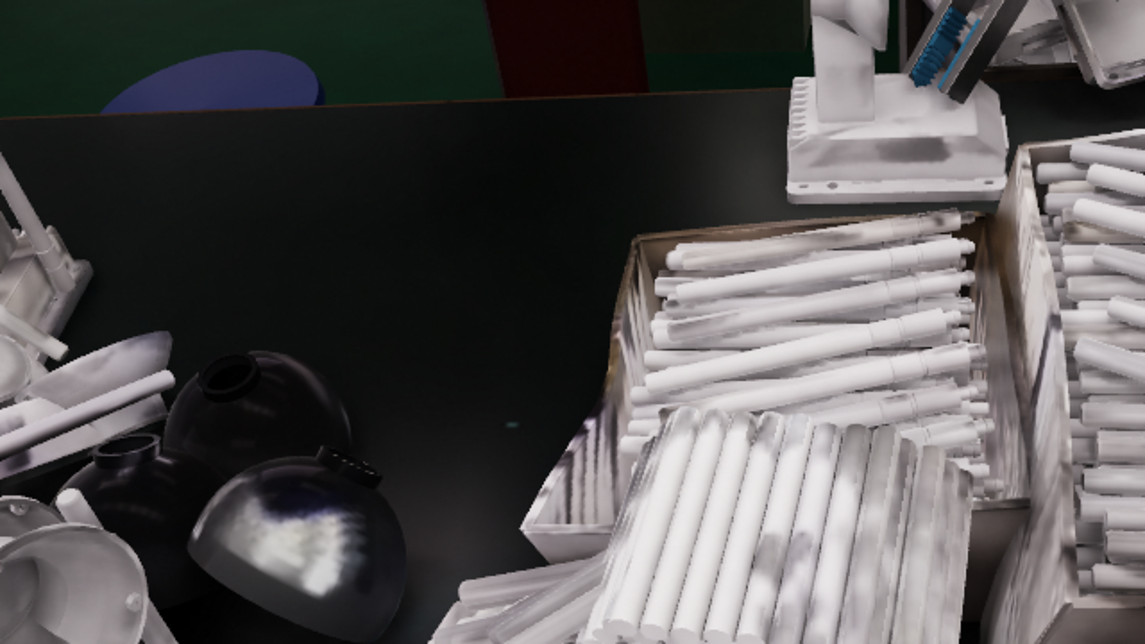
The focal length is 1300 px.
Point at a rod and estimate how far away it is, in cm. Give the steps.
Pixel: (841, 235)
Opposite edges: (683, 261), (974, 216)
Span in the image = sqrt((974 - 683)^2 + (261 - 216)^2) = 294 px
Real span ≈ 15.2 cm
Distance = focal length * real span / span in the image = 1300 * 15.2 / 294 = 67.2 cm
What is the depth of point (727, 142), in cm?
87.8
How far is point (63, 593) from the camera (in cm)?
50.7
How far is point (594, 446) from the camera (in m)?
0.613
